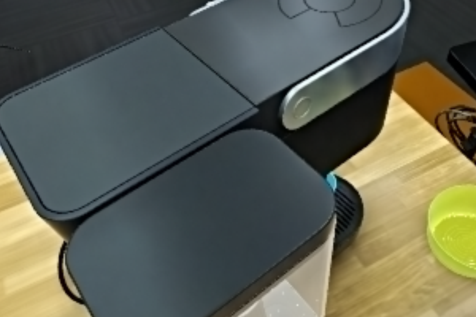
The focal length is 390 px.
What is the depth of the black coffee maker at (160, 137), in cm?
23.6
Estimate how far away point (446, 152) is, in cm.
59.5
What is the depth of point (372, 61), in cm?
26.8
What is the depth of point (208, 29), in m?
0.276
